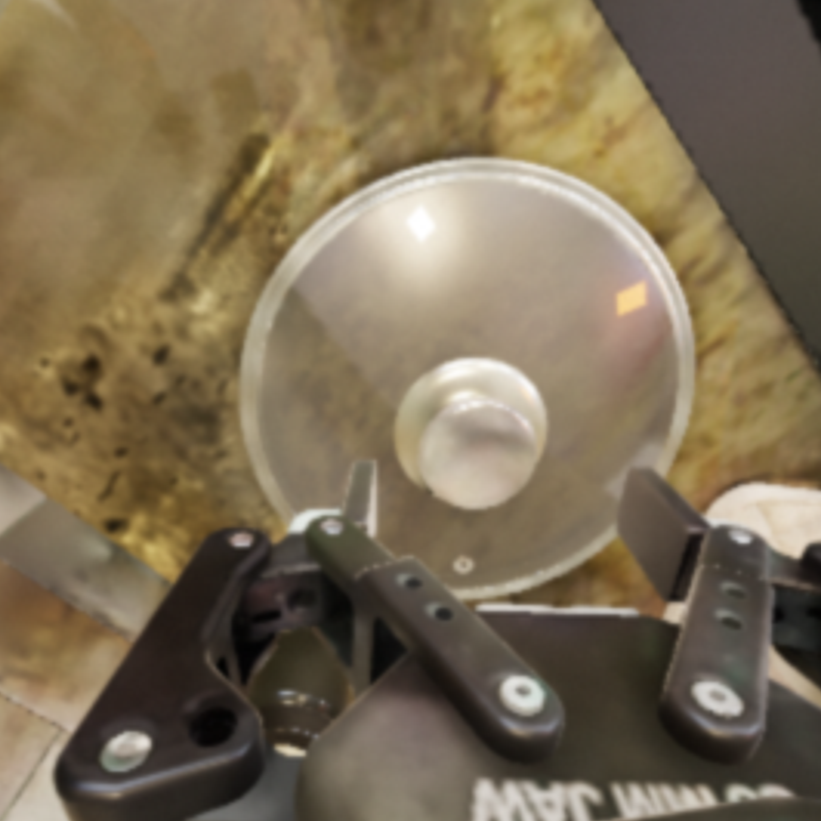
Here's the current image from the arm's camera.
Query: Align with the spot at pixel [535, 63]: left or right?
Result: right
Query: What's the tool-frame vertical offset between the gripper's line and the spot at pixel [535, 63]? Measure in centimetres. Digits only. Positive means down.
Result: -12.0
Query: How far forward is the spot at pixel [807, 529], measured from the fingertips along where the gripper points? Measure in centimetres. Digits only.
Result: 7.3
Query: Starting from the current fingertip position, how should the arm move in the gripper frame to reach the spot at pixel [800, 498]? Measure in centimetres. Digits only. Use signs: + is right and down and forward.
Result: (+15.9, +4.3, +7.1)
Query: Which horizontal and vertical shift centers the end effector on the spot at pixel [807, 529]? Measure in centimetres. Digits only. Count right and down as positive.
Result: (+17.0, +6.1)
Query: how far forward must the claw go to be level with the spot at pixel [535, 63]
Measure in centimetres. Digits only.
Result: 8.4
